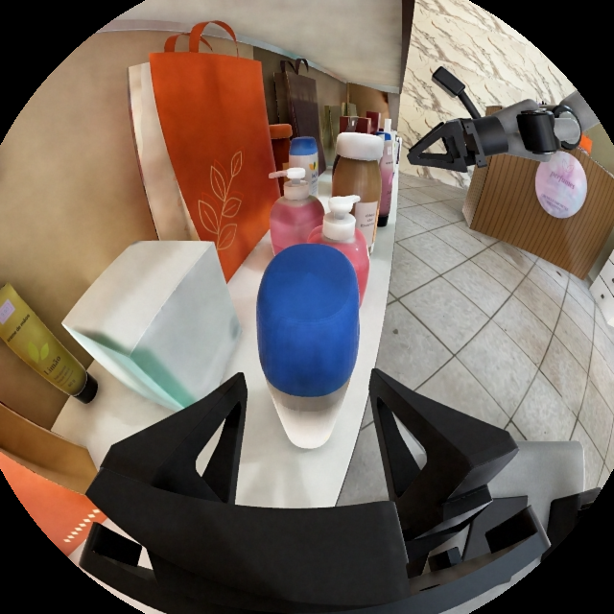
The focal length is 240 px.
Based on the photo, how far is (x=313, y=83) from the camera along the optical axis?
1.408ft

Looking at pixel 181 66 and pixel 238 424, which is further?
pixel 181 66

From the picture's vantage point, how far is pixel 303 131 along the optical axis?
17.26 inches

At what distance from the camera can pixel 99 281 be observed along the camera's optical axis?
5.14 inches

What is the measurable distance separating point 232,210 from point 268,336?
24.8 centimetres

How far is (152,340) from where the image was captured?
0.106 metres

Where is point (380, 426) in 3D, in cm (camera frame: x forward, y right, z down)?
(9.6, 3.3, 5.4)

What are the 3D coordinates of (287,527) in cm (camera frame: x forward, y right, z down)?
(3.0, -0.4, 4.0)

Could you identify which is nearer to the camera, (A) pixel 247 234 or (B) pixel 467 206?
(A) pixel 247 234

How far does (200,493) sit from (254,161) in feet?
1.163

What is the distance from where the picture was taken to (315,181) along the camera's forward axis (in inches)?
13.69

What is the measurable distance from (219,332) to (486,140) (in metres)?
0.376

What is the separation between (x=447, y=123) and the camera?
0.613 feet

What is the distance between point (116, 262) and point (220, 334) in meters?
0.107

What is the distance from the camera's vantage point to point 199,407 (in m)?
0.071

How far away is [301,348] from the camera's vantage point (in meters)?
0.063

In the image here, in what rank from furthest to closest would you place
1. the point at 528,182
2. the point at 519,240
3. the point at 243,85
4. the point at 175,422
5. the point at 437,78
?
the point at 519,240 → the point at 528,182 → the point at 243,85 → the point at 437,78 → the point at 175,422
